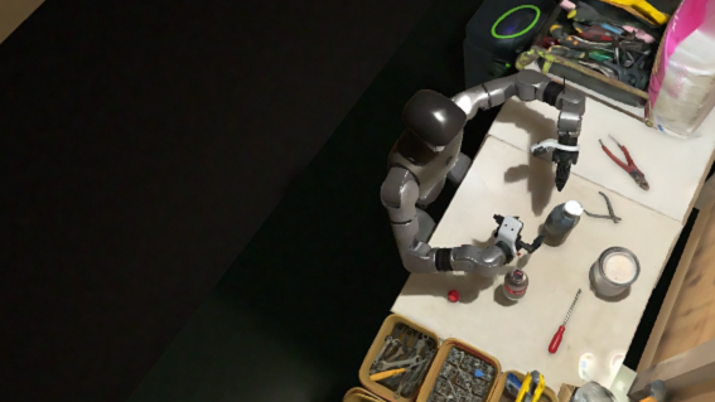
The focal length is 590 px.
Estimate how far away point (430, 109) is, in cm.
130.2
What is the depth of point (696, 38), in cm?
140.6
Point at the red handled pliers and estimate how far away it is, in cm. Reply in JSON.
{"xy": [633, 170], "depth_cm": 177.3}
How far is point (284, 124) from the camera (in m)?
2.766
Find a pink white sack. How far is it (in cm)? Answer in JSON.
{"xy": [686, 72], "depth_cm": 152.5}
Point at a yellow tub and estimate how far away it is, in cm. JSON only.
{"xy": [389, 324], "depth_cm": 164.2}
